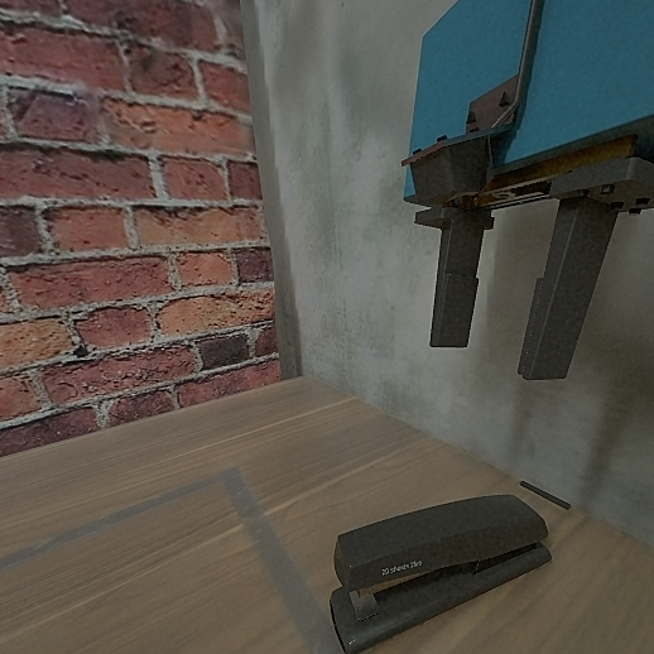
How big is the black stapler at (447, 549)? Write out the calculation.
Actual size ≈ 15.3 cm
Endpoints: (329, 606), (532, 508)
Size in the image = sqrt((532 - 329)^2 + (606 - 508)^2) = 225 px
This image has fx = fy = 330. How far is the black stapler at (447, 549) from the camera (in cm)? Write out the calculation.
Depth = focal length * actual size / size in the image = 330 * 15.3 / 225 = 22.4 cm
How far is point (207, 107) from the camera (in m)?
0.53
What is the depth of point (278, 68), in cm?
55.3
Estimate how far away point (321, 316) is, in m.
0.61
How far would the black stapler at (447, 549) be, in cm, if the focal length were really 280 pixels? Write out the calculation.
Depth = focal length * actual size / size in the image = 280 * 15.3 / 225 = 19.0 cm
